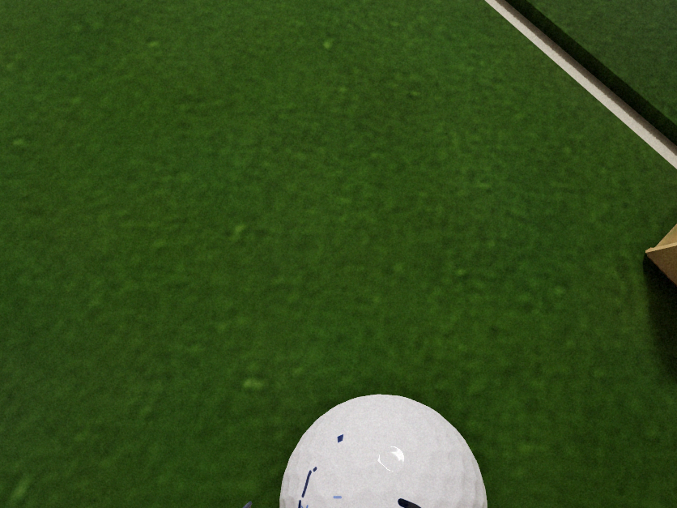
Camera distance of the surface at [2, 62]? Reply in plain English. From the viewpoint of this photo, the surface at [2, 62] is 7.4 inches away.
Pick the nearer of the surface at [636, 371] and the surface at [350, 122]. Reply in plain English. Depth-wise, of the surface at [636, 371] and the surface at [350, 122], the nearer is the surface at [636, 371].
Could you estimate how far the surface at [393, 209] is from the camera? Reply in plain English. In camera coordinates, the surface at [393, 209] has a depth of 6.1 inches.
depth check: the surface at [487, 285] beyond the surface at [47, 26]? no
Is the surface at [205, 177] less than 10 inches out from the lens? yes
